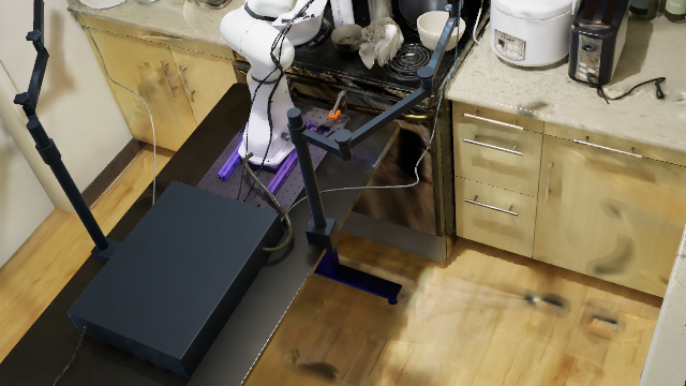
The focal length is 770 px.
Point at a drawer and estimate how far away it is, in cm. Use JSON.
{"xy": [493, 146], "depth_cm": 253.5}
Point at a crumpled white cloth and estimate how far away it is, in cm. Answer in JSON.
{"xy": [382, 35], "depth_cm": 252.0}
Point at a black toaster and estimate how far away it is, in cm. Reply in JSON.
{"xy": [602, 38], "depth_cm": 224.9}
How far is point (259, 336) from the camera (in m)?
1.937
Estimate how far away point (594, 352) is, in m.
2.734
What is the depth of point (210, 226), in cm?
207.8
